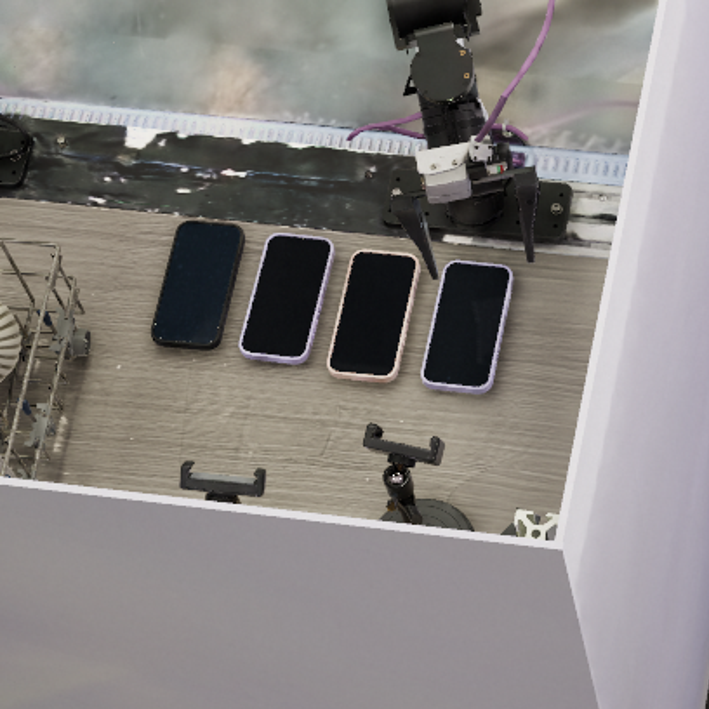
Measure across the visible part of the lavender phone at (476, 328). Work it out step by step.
Physical span ≈ 7.6 cm
Opposite edges: (432, 319), (502, 334)
Span in pixels = √((502 - 432)² + (334 - 319)²) = 72 px
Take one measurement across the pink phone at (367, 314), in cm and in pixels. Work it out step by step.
Physical span ≈ 7.7 cm
Opposite edges: (339, 308), (408, 323)
Span in pixels = √((408 - 339)² + (323 - 308)²) = 71 px
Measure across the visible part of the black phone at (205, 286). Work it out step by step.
Physical span ≈ 8.0 cm
Opposite edges: (163, 276), (232, 293)
Span in pixels = √((232 - 163)² + (293 - 276)²) = 71 px
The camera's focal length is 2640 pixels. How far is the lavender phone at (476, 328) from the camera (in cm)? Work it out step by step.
Distance from the camera = focal length · physical span / span in pixels = 2640 · 7.6 / 72 = 278.7 cm
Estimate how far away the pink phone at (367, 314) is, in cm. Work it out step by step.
Distance from the camera = focal length · physical span / span in pixels = 2640 · 7.7 / 71 = 286.3 cm
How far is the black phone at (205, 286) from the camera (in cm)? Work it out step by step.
Distance from the camera = focal length · physical span / span in pixels = 2640 · 8.0 / 71 = 297.5 cm
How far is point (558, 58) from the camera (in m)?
2.93
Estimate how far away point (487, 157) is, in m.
2.38
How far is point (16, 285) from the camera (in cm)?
285.8
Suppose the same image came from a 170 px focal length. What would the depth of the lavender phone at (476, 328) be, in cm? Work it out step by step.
Distance from the camera = focal length · physical span / span in pixels = 170 · 7.6 / 72 = 17.9 cm
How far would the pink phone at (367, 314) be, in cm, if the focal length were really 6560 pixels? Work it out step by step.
Distance from the camera = focal length · physical span / span in pixels = 6560 · 7.7 / 71 = 711.4 cm
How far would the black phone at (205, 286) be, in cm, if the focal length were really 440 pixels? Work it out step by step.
Distance from the camera = focal length · physical span / span in pixels = 440 · 8.0 / 71 = 49.6 cm
